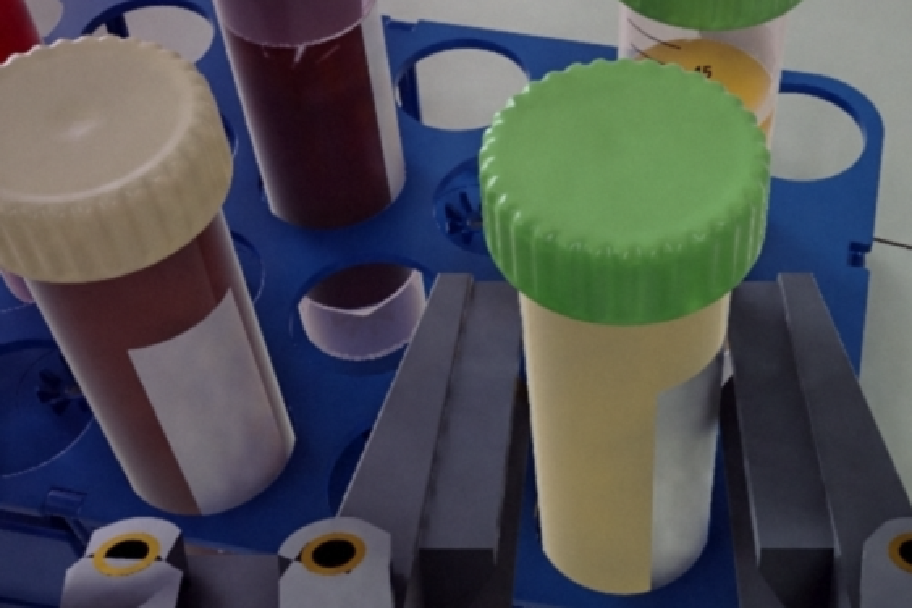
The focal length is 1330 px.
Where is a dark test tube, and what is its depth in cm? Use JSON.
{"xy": [325, 122], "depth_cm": 23.4}
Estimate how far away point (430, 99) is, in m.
0.35
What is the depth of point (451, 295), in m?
0.18
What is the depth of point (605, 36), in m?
0.36
